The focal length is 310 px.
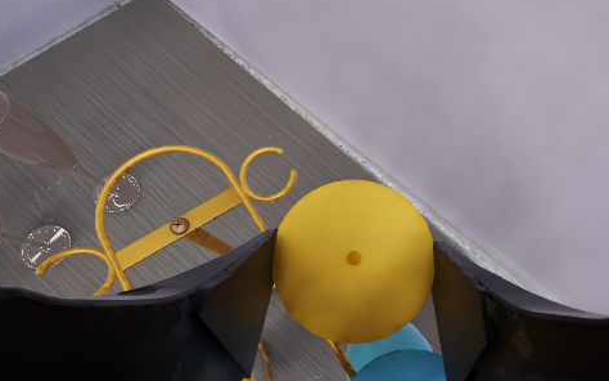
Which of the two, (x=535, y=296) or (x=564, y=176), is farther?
(x=564, y=176)

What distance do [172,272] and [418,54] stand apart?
18.36 inches

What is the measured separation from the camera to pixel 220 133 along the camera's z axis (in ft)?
2.03

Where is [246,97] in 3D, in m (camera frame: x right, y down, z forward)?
(-0.094, -0.168, 0.648)

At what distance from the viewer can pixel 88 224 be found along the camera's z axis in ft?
1.86

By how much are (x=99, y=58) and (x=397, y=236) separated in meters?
0.75

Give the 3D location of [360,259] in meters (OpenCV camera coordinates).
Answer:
(0.029, 0.034, 0.142)

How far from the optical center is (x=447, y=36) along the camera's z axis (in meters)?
0.30

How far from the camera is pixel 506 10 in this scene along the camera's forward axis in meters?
0.24

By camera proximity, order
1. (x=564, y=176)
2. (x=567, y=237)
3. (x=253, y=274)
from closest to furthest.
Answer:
(x=253, y=274)
(x=564, y=176)
(x=567, y=237)

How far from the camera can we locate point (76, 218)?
0.57m

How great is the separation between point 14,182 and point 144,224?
222 millimetres

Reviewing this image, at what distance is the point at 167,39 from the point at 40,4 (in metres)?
0.25

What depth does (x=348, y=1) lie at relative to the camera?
1.238 ft

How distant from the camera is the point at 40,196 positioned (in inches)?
23.44

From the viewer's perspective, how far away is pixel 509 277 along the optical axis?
0.48 m

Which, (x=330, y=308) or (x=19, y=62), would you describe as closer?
(x=330, y=308)
